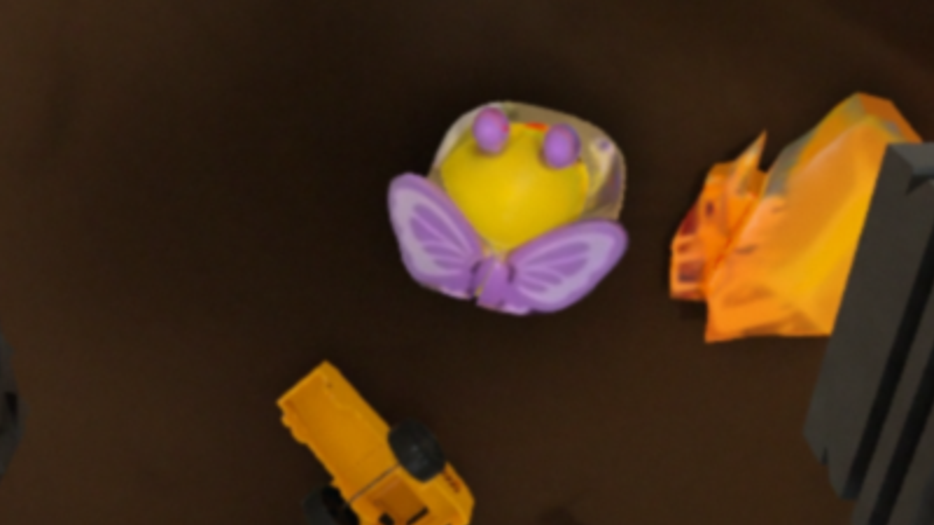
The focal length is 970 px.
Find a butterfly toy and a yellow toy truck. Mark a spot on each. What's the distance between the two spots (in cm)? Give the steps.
Butterfly toy: pixel (545, 241), depth ≈ 24.8 cm
Yellow toy truck: pixel (384, 465), depth ≈ 31.3 cm
Gap across the image ≈ 7.7 cm
Depth gap = 31.3 − 24.8 = 6.5 cm
Straight-line distance = √(gap across the image² + depth gap²) = √(7.7² + 6.5²) = 10.1 cm
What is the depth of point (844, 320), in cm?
6.9
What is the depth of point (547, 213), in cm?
24.8
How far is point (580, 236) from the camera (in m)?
0.246
